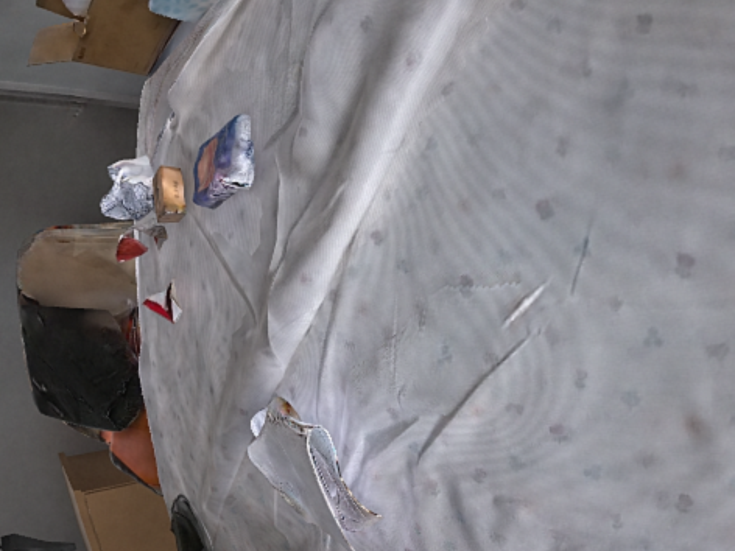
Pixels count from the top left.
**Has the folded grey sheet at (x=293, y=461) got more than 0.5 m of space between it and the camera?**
no

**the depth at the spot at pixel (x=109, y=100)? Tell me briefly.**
Looks like 1.600 m.

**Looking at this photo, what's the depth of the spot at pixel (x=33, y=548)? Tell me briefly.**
0.356 m, roughly.

